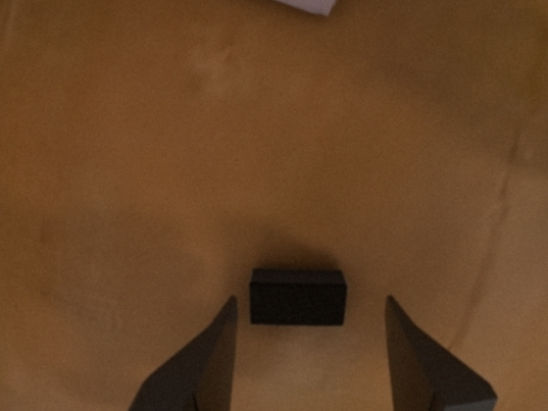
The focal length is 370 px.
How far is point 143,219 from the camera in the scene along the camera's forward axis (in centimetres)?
20.0

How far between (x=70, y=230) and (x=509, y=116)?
10.45 inches

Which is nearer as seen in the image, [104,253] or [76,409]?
[104,253]

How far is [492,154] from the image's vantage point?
0.183 metres

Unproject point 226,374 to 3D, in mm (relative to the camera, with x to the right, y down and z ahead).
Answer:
(-22, 75, 154)

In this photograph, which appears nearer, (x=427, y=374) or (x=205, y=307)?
(x=427, y=374)

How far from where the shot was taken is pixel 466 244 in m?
0.197

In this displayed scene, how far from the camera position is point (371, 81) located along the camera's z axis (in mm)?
176

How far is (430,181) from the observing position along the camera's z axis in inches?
7.41

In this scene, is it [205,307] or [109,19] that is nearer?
[109,19]

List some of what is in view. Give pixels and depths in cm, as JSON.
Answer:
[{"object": "black block", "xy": [280, 307], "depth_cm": 18.7}]

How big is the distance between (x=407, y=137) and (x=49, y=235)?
8.60 inches

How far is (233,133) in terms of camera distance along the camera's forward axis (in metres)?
0.186

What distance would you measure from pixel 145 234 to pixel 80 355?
0.377ft

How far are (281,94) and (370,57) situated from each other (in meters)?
0.049

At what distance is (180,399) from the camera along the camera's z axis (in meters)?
0.109

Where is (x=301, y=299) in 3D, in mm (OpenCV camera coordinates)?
(14, 48, 186)

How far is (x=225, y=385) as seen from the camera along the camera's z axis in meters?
0.152
